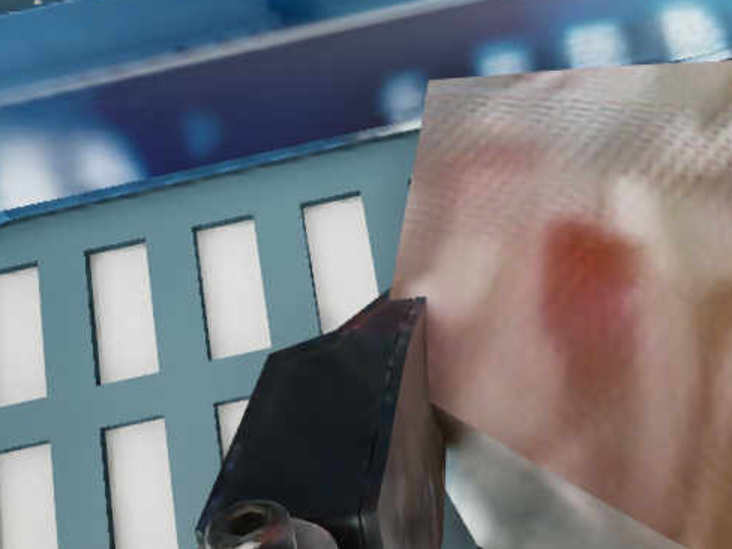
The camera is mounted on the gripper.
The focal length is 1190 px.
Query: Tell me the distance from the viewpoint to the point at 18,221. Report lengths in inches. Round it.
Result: ~7 inches.
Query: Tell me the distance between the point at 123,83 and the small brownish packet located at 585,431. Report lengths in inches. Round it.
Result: ~4 inches.
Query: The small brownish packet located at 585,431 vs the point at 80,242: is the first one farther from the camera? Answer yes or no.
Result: No.
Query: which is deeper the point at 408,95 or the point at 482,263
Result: The point at 408,95.
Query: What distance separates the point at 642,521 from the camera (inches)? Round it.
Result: ~4 inches.
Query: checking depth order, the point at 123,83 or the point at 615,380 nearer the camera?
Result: The point at 615,380.
